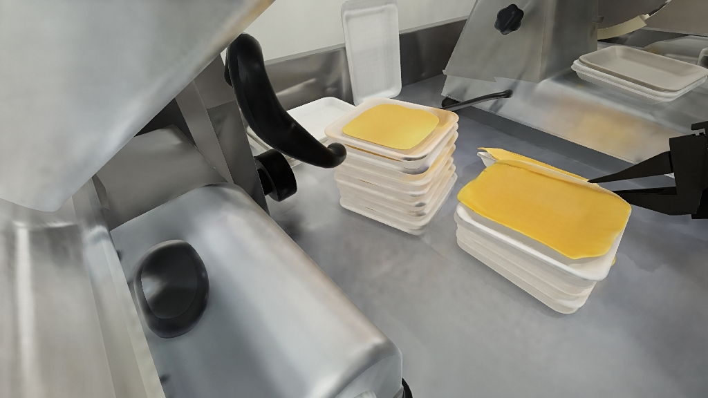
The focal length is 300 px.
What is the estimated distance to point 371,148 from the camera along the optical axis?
0.31 m

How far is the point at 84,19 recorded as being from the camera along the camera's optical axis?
0.417ft

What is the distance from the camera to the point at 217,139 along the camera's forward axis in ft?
0.89

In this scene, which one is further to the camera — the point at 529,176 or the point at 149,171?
the point at 149,171

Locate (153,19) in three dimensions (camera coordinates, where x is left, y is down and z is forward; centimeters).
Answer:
(9.7, -8.7, 14.3)

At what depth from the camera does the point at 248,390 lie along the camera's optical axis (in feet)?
0.42

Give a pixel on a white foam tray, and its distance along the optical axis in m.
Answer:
[660, 69], 0.446 m

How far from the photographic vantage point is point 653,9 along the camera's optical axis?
0.47 meters

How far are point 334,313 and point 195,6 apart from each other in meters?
0.17

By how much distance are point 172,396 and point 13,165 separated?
126 millimetres

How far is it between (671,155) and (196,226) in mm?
407

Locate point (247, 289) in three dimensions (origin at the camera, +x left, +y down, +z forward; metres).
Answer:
(0.059, 0.051, 0.165)

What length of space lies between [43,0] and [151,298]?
0.457ft

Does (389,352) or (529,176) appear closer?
(389,352)

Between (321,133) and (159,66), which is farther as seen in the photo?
(321,133)

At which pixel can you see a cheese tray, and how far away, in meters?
(559,218), 0.288 meters

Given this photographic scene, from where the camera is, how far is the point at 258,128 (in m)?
0.22

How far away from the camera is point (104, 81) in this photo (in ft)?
0.46

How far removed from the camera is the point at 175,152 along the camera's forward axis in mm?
386
